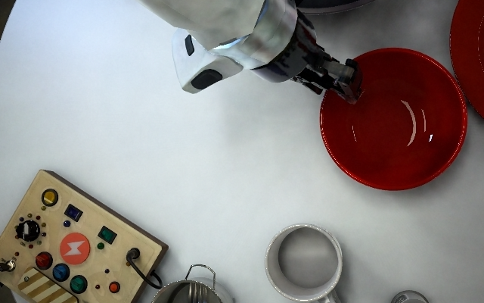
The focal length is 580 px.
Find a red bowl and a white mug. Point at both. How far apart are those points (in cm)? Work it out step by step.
Red bowl: at (407, 117), depth ≈ 70.2 cm
White mug: at (304, 271), depth ≈ 70.1 cm
Difference across the image ≈ 22.4 cm
Depth difference = 70.2 − 70.1 = 0.1 cm
Total distance = √(difference across the image² + depth difference²) = √(22.4² + 0.1²) = 22.4 cm
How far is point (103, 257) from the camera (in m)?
0.723
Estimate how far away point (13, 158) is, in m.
0.793
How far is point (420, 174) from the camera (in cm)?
65.9
